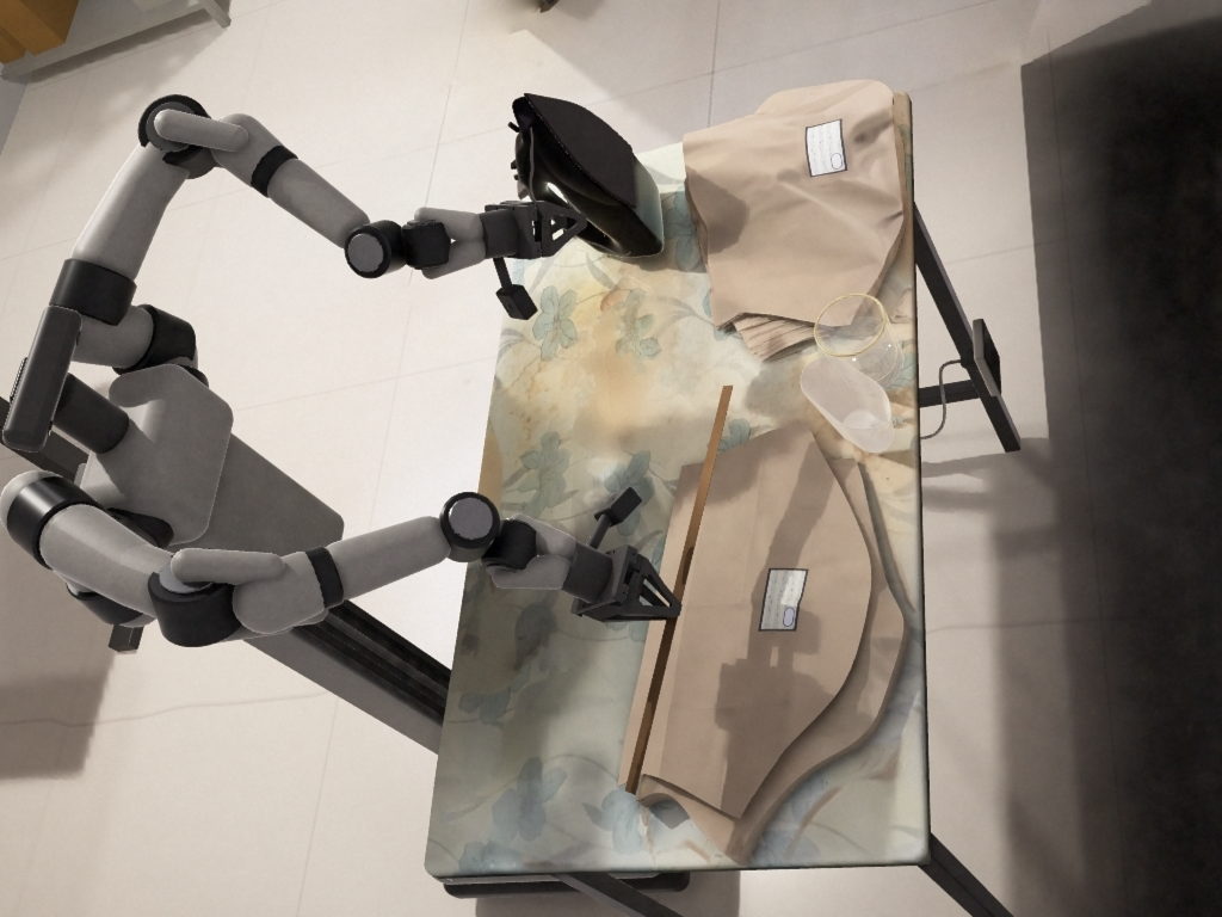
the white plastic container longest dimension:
14 cm
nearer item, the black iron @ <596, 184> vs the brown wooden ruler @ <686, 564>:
the brown wooden ruler
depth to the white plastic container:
171 cm
